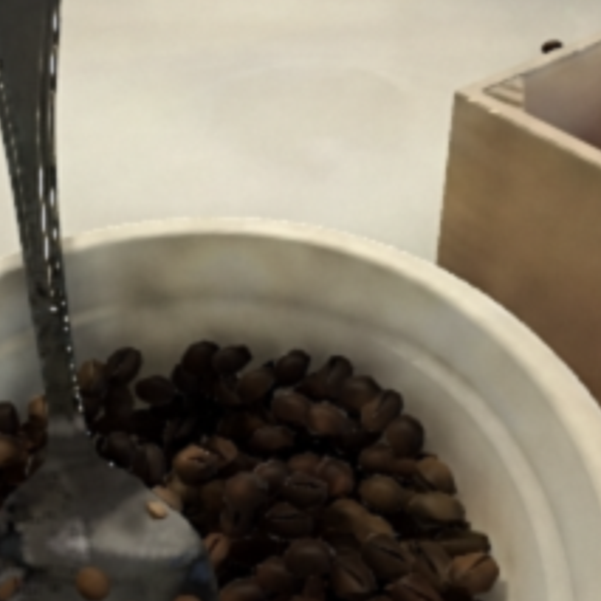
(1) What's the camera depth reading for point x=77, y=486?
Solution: around 4.5 in
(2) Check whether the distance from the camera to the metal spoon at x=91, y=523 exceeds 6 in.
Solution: no
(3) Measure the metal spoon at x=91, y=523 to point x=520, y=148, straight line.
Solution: around 4.8 in
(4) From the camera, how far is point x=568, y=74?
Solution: around 6.7 in
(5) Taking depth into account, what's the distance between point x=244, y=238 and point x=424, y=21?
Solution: around 10.9 in
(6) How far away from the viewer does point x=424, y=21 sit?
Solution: around 14.4 in
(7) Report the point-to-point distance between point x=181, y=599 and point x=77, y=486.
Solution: around 1.2 in
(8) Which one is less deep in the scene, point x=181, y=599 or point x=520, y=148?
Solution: point x=181, y=599
